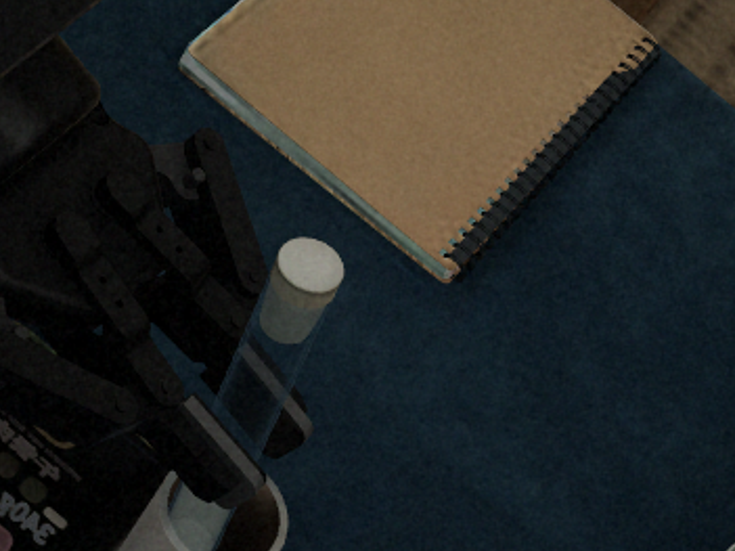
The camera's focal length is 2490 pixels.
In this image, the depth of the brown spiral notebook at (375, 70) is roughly 1107 millimetres.
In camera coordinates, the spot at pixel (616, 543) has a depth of 1022 millimetres.
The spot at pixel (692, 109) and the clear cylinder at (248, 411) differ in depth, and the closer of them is the clear cylinder at (248, 411).
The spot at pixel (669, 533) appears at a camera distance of 1036 millimetres.
